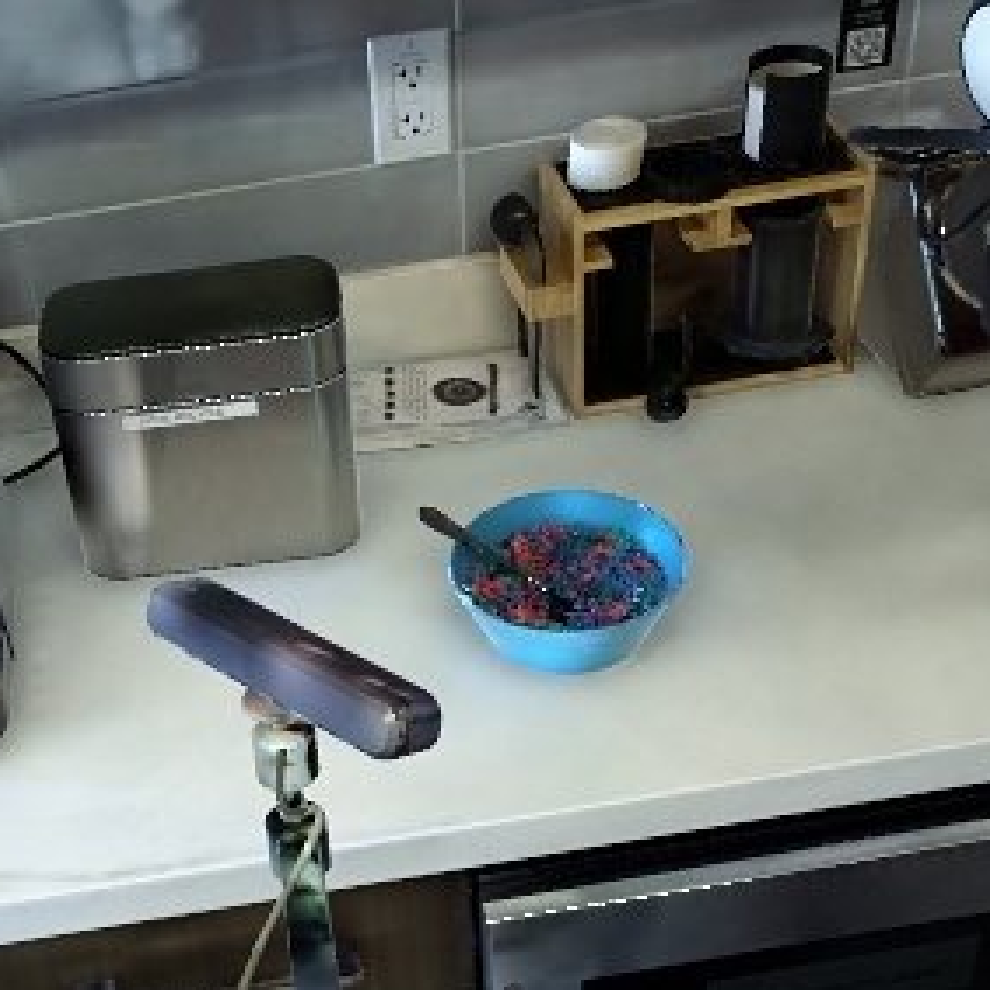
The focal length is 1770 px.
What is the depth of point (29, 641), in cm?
143.3
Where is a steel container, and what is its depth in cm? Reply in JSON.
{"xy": [134, 386], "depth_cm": 135.7}
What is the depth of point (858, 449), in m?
1.497
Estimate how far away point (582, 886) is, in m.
1.240
